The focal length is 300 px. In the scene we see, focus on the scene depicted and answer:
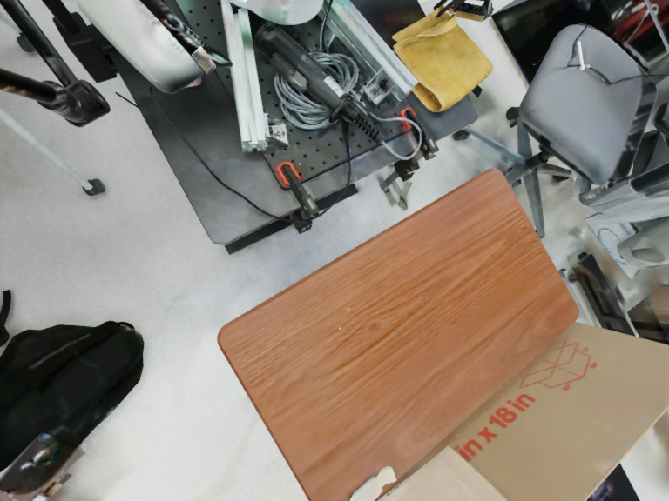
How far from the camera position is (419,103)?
0.62 metres

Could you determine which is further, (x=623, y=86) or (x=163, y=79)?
(x=623, y=86)

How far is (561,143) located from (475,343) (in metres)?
0.79

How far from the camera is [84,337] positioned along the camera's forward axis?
0.94m

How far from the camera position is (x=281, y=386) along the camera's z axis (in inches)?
17.57

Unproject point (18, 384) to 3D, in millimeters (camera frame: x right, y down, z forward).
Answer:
(-906, 386, 874)

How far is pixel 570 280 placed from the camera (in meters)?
1.47

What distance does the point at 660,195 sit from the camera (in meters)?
0.92

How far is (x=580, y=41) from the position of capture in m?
0.99

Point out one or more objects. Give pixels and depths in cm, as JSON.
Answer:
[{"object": "yellow towel", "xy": [433, 61], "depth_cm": 60.4}, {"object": "white curved shell", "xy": [164, 36], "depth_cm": 35.8}]

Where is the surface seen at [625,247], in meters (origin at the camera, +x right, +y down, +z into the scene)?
(1.101, -0.012, 1.151)

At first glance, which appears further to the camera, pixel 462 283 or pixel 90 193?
pixel 90 193

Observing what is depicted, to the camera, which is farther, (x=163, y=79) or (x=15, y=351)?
(x=15, y=351)

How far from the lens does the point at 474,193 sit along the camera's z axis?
575 millimetres

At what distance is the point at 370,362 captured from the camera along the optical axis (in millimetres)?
483

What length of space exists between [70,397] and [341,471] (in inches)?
35.58

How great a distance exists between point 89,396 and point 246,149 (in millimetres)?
931

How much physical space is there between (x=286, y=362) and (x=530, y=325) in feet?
1.48
